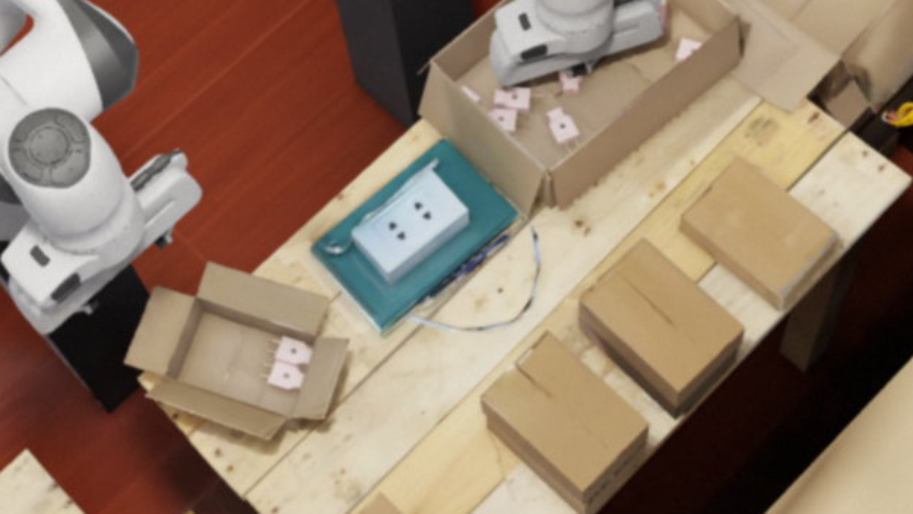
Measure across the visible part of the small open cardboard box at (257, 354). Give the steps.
Physical span ≈ 23.3 cm
Edge pixels: (141, 316), (335, 381)
Span in pixels = sqrt((335 - 141)^2 + (381 - 316)^2) = 205 px
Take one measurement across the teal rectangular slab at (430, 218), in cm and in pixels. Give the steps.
Physical span ≈ 21.3 cm
Edge pixels: (343, 293), (481, 175)
Span in pixels = sqrt((481 - 343)^2 + (293 - 175)^2) = 182 px
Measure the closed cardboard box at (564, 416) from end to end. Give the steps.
Physical span ≈ 14.9 cm
Edge pixels: (510, 366), (619, 467)
Span in pixels = sqrt((619 - 510)^2 + (467 - 366)^2) = 149 px
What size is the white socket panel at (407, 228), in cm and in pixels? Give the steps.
Physical span ≈ 12.1 cm
Edge pixels: (369, 259), (452, 193)
Span in pixels = sqrt((452 - 369)^2 + (259 - 193)^2) = 106 px
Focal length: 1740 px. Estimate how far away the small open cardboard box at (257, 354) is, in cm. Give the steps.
Depth = focal length * physical span / span in pixels = 1740 * 23.3 / 205 = 197.8 cm
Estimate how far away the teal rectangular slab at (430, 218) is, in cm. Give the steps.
Depth = focal length * physical span / span in pixels = 1740 * 21.3 / 182 = 203.6 cm
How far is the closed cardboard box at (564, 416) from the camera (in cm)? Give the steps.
Depth = focal length * physical span / span in pixels = 1740 * 14.9 / 149 = 174.0 cm
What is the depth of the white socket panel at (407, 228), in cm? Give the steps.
Depth = focal length * physical span / span in pixels = 1740 * 12.1 / 106 = 198.6 cm
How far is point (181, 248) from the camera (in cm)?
265.0
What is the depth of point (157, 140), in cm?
275.1
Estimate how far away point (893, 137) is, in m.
2.505
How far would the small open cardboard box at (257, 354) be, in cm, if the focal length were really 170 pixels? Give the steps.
Depth = focal length * physical span / span in pixels = 170 * 23.3 / 205 = 19.3 cm
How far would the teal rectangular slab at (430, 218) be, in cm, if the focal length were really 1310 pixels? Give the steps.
Depth = focal length * physical span / span in pixels = 1310 * 21.3 / 182 = 153.3 cm
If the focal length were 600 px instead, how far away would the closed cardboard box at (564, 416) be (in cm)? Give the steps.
Depth = focal length * physical span / span in pixels = 600 * 14.9 / 149 = 60.0 cm
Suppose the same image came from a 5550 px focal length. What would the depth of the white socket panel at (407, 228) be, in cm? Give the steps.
Depth = focal length * physical span / span in pixels = 5550 * 12.1 / 106 = 633.5 cm
